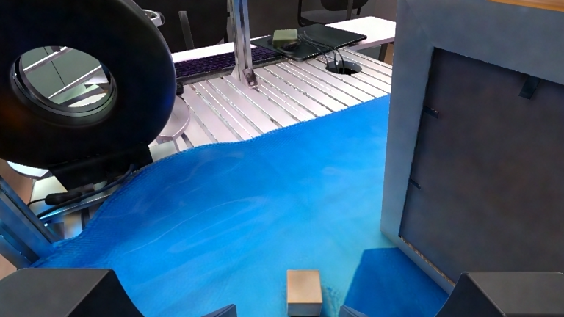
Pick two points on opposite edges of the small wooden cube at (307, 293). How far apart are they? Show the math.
Physical span ~ 3.0 cm
Edges: (286, 293), (321, 293)
Span in the image = 321 - 286 = 35 px
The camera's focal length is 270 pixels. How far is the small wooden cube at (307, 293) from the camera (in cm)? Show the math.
Depth = focal length * physical span / span in the image = 270 * 3.0 / 35 = 23.1 cm
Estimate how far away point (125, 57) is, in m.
0.31
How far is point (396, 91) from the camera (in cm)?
17.0
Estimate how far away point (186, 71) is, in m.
0.69
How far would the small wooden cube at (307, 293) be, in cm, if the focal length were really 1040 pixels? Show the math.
Depth = focal length * physical span / span in the image = 1040 * 3.0 / 35 = 89.1 cm
